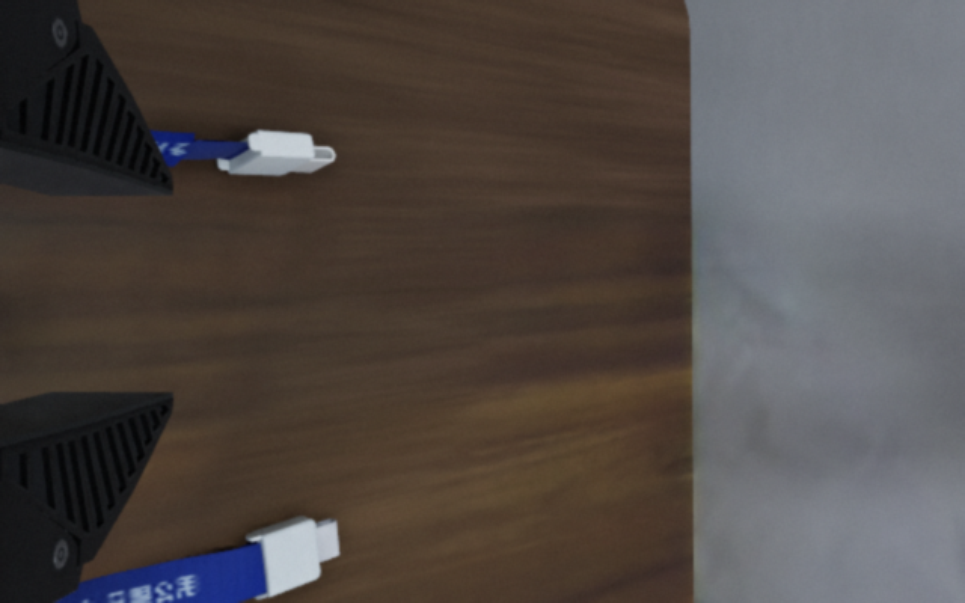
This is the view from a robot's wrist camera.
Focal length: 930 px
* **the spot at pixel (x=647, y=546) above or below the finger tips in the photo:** below
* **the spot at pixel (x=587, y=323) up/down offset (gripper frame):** down 1.5 cm
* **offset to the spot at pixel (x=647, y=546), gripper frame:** right 16.1 cm, down 14.4 cm, forward 33.3 cm
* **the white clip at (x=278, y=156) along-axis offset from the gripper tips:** 13.4 cm
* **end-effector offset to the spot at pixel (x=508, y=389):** right 8.3 cm, down 4.7 cm, forward 25.5 cm
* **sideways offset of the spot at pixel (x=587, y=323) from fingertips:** right 12.4 cm
